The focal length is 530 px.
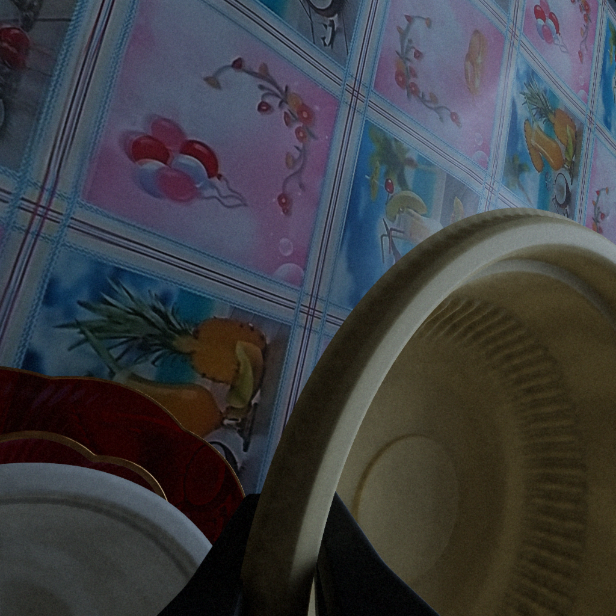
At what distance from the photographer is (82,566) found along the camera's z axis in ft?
0.65

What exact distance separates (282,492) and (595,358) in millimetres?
116

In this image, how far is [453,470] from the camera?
0.16m

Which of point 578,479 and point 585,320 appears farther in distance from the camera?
point 578,479

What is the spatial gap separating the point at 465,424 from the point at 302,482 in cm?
10.4

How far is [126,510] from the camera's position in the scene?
16.5 centimetres

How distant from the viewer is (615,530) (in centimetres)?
16.0

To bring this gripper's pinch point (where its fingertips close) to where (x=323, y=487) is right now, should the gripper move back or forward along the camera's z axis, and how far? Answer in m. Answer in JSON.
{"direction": "back", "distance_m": 0.033}

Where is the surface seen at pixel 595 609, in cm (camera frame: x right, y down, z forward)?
(8.4, 8.9, 15.6)

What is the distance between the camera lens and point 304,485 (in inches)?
2.89

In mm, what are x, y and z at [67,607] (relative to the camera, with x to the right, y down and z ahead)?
(-91, 113, 200)

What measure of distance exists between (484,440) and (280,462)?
0.367ft

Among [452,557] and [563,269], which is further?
[452,557]

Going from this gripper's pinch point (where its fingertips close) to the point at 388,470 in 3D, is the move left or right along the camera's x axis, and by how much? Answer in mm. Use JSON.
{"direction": "right", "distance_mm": 26}

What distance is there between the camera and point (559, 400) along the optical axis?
164 millimetres

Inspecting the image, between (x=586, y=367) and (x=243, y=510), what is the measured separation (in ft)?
0.37

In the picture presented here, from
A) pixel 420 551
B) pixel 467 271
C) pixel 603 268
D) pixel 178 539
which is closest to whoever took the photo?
pixel 467 271

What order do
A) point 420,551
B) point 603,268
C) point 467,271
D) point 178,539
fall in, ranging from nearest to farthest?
point 467,271 → point 603,268 → point 420,551 → point 178,539

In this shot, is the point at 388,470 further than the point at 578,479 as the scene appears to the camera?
No

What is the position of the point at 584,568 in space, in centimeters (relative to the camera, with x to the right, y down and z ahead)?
(8.4, 8.0, 16.2)

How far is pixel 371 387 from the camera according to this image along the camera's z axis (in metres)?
0.08

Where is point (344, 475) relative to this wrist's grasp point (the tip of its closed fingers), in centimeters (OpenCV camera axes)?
(1.4, 0.2, 2.9)

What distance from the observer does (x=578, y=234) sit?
0.11 metres

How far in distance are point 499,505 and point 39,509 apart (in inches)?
5.78

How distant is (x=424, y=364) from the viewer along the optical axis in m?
0.15

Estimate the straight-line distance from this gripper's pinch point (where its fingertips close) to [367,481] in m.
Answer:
0.04
